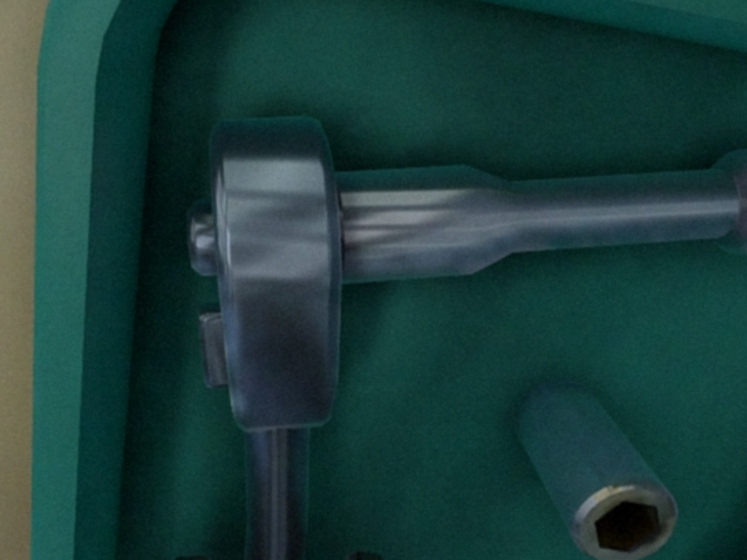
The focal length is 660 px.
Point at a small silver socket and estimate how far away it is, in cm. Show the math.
Location: (552, 434)
Opposite edges: (553, 501), (630, 442)
Size in the image = √((630 − 553)² + (501 − 442)²) = 97 px
Physical size ≈ 1.2 cm
Depth = focal length × physical size ÷ size in the image = 660 × 1.2 ÷ 97 = 8.2 cm
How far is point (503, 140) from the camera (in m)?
0.080
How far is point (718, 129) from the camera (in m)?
0.080
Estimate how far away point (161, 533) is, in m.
0.102
